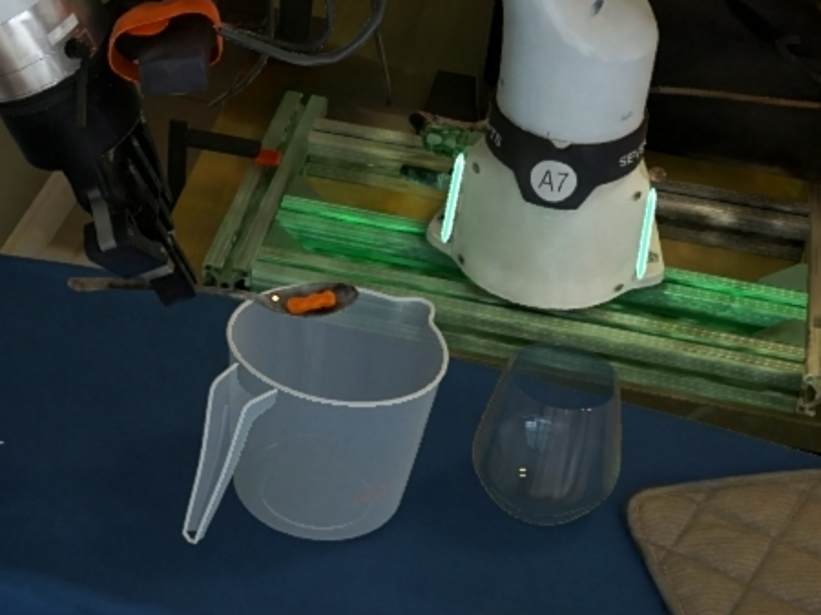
Input: Does the width of the clear glass exceed 0.4 feet?
[A] No
[B] Yes
Output: A
Input: Find the distance between the clear glass and the camera.
[A] 2.9 feet
[B] 1.3 feet
[C] 4.4 feet
[D] 1.9 feet
Output: C
Input: depth of the translucent measuring cup at column 338, row 438
[A] 4.2 feet
[B] 2.6 feet
Output: A
